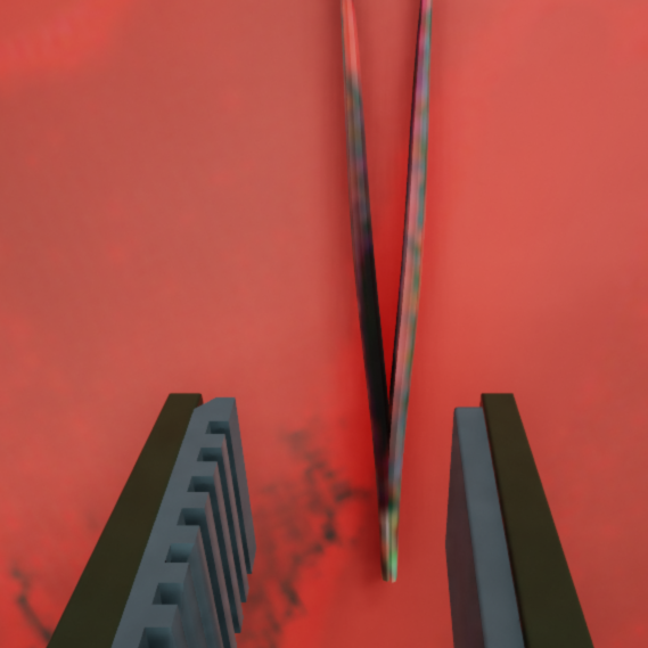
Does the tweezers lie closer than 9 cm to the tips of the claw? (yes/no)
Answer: Yes.
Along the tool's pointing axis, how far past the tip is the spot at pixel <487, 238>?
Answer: 5.1 cm ahead.
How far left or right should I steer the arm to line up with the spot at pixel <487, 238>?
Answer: Approximately 2.2 cm right.
